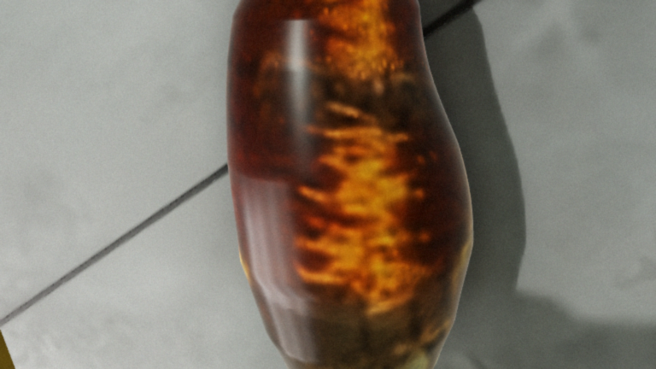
fingertips to the surface at (236, 27) along approach axis = 3.4 cm.
sideways alignment to the surface at (443, 226) = 1.6 cm right.
end effector to the surface at (382, 151) axial = 1.9 cm.
the surface at (443, 226) distance along gripper axis = 1.9 cm.
end effector lateral offset to the surface at (382, 151) = 0.5 cm right.
